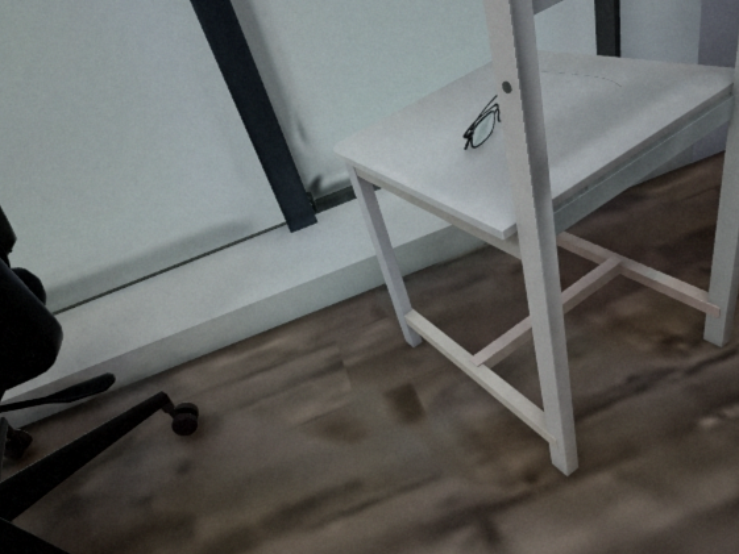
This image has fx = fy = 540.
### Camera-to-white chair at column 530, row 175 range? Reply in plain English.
Roughly 48.9 centimetres.

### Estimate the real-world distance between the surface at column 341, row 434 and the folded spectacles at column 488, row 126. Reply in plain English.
It comes to 57.3 centimetres.

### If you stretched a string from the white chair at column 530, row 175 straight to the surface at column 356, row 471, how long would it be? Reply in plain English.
Somewhere around 59.3 centimetres.

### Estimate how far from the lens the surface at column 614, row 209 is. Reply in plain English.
125.4 centimetres or so.

